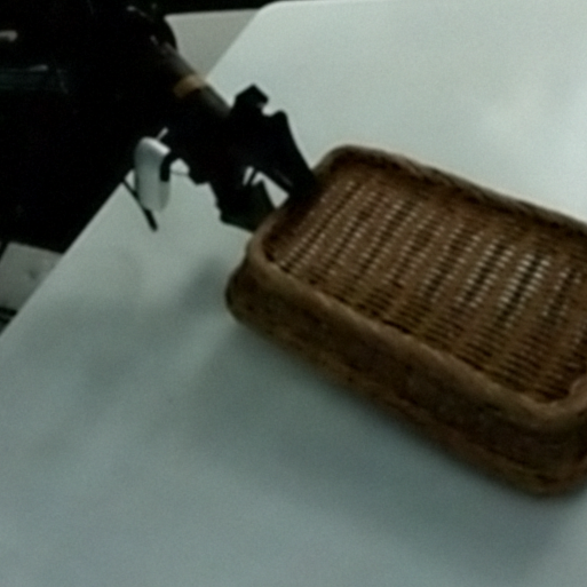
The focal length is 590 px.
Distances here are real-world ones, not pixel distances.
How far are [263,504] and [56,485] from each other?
0.174 metres

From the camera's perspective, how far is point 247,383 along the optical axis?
511 mm

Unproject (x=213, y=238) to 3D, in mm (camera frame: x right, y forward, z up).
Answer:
(-95, 645, 61)

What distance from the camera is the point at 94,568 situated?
1.346 ft

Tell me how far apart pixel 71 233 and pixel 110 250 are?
4.456 feet

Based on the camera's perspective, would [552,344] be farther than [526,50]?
No

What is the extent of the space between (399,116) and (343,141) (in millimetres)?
76

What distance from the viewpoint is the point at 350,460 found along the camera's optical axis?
18.02 inches

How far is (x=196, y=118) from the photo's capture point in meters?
0.517

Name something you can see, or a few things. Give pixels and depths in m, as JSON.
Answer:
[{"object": "brown wicker basket", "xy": [574, 415], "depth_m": 0.398}]

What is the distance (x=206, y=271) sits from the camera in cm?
61.1

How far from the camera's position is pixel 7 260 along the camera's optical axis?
1093 mm

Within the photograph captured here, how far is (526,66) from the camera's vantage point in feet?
2.598

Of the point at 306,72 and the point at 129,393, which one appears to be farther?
the point at 306,72

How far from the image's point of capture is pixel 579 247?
46.0 centimetres

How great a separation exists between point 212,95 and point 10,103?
54.0 cm

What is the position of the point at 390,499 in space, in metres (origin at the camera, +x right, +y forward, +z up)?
(0.062, 0.436, -0.146)

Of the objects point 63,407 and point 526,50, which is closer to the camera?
point 63,407
